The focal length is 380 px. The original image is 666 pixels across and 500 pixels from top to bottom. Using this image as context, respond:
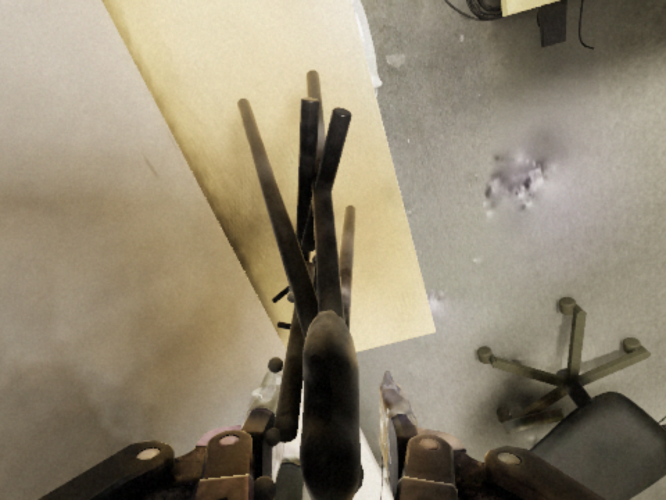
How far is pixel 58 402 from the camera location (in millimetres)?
145

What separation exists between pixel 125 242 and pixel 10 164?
0.062 meters

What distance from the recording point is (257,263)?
39.7 cm

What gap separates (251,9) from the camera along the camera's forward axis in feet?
0.990

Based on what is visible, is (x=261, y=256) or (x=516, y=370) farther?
(x=516, y=370)

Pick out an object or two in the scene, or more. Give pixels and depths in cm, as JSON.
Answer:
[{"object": "office chair", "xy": [622, 442], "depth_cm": 112.3}, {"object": "small black tripod", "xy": [325, 338], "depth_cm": 11.7}]

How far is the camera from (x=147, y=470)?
3.50 inches

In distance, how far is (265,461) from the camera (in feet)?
0.365

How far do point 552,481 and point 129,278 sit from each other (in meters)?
0.198

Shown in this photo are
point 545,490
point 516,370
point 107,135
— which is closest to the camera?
point 545,490

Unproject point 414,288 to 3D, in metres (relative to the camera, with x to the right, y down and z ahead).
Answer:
(0.087, 0.041, 0.407)

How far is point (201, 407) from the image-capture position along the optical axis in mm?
225

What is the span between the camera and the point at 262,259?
0.395 metres

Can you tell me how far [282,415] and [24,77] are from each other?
0.190 meters

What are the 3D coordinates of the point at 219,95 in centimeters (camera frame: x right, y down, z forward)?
(-9.6, -13.2, 32.9)

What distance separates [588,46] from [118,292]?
1382 millimetres

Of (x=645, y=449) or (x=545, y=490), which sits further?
(x=645, y=449)

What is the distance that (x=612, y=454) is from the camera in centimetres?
114.4
